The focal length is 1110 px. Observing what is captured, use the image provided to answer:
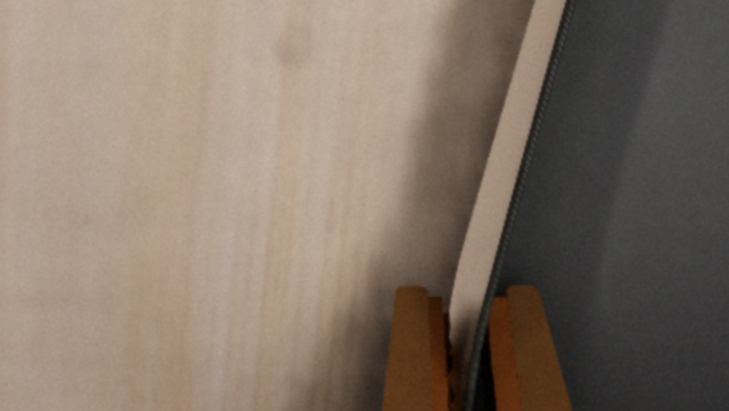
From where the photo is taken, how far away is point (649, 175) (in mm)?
154

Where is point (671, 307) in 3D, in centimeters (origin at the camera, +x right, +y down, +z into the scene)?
(4.4, 1.5, 15.9)

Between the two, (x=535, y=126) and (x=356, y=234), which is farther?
(x=356, y=234)

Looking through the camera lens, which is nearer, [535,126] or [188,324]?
[535,126]

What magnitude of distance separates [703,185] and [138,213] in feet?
0.276

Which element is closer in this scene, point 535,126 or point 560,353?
point 535,126

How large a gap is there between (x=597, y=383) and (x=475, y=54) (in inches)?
2.03

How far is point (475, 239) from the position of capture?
14.7 centimetres

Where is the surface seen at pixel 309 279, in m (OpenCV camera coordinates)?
(-0.009, 0.011, 0.173)

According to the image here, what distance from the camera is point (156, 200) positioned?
0.561ft

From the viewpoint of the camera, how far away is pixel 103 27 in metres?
0.165

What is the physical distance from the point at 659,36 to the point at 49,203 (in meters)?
0.094

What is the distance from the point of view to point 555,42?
122mm

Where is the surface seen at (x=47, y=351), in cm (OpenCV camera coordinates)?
(-5.0, 2.3, 17.7)

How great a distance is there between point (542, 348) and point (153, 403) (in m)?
0.068

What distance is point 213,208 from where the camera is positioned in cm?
17.1

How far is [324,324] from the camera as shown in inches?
6.89

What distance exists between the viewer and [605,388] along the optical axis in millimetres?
162

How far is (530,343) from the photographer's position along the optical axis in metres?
0.143

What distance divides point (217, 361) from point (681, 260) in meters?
0.073

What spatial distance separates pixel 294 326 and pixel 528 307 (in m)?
0.043
